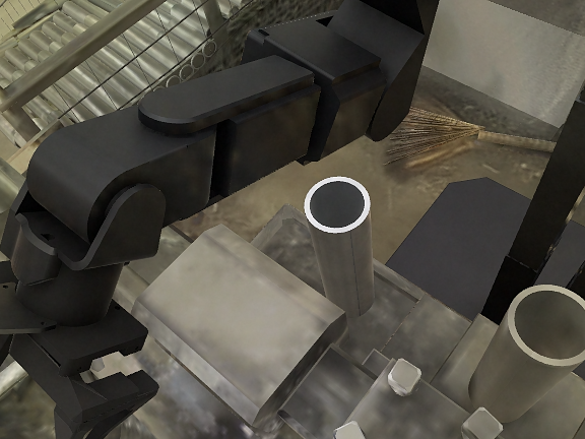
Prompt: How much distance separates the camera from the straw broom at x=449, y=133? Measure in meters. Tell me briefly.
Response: Around 1.642m.

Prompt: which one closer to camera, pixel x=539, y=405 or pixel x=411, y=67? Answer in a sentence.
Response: Pixel x=539, y=405 is closest.

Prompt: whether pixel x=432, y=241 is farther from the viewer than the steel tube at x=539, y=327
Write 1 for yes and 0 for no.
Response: 1

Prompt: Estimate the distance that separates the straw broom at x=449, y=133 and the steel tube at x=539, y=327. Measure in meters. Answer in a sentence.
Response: They're about 1.364m apart.

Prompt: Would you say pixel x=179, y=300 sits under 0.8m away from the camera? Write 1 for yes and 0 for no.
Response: 1

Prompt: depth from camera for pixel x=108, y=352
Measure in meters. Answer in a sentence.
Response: I'd say 0.326m.

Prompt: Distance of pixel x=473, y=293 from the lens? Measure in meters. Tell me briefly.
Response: Depth: 1.180m.

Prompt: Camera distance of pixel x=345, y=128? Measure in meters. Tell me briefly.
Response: Looks like 0.465m.

